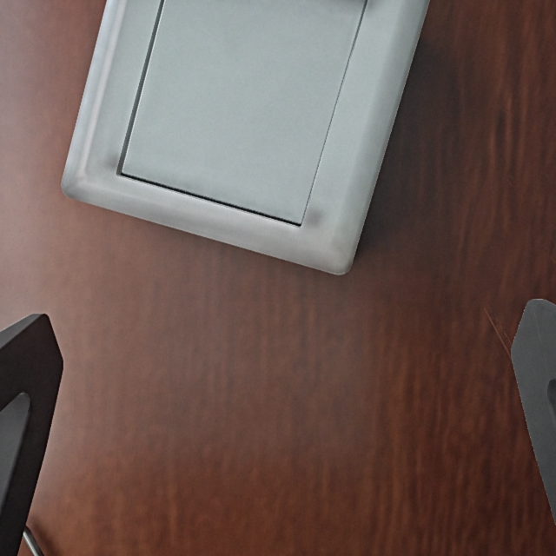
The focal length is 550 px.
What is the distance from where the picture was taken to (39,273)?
20.1 cm

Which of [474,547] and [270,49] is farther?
[474,547]

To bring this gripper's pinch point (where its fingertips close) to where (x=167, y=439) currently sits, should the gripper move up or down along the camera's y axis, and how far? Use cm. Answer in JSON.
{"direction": "down", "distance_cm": 4.9}

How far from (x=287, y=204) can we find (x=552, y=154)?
0.101 metres

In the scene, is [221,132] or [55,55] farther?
[55,55]

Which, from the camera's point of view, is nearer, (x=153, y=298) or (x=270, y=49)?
(x=270, y=49)

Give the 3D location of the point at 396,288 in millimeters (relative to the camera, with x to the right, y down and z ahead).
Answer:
(42, 4, 195)

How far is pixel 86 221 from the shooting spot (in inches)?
7.85

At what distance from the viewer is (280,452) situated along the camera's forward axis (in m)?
0.201

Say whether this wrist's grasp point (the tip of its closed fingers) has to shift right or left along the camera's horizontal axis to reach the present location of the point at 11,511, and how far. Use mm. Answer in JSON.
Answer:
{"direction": "left", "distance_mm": 45}

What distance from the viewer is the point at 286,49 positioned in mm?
150

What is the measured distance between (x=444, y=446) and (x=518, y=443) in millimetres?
26

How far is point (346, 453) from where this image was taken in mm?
200

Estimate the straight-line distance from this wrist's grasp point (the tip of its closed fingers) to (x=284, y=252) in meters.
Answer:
0.052

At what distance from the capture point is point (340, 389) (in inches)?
7.82

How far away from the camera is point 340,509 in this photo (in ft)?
0.660

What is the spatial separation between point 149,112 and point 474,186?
11.2 cm

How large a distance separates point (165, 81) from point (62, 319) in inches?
3.86

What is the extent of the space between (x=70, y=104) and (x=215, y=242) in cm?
7.1

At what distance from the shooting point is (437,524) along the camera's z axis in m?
0.200

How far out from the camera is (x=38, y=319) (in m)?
0.099

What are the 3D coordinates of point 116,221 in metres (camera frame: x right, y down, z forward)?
(-0.058, -0.020, 0.199)

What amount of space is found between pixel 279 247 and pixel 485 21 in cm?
11.1

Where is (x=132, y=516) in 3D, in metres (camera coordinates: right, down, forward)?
(-0.054, 0.089, 0.205)

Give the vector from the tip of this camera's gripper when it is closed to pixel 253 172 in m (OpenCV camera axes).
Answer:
(-0.008, -0.040, 0.047)
